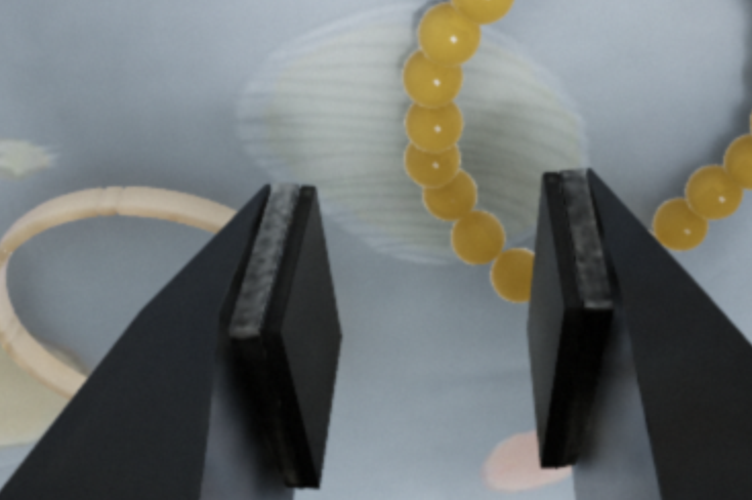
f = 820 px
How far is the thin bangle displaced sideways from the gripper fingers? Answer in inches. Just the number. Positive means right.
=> -2.1
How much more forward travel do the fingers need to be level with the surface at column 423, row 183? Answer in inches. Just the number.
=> 0.8
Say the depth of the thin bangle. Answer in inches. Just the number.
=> 4.9
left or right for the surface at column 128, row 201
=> left
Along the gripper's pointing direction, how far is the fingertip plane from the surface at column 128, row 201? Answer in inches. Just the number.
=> 0.9
